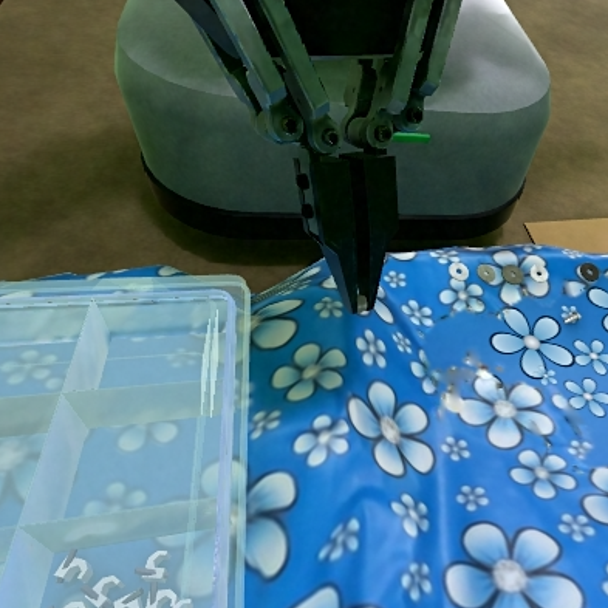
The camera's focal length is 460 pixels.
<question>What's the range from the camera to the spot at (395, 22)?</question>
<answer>The depth is 144 mm.</answer>
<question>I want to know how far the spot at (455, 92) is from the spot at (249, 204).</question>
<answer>approx 293 mm</answer>
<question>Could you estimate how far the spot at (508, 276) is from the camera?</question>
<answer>Close to 363 mm.</answer>
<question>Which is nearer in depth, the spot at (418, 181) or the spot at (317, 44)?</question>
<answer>The spot at (317, 44) is closer to the camera.</answer>
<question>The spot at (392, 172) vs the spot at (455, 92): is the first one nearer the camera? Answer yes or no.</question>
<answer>Yes</answer>
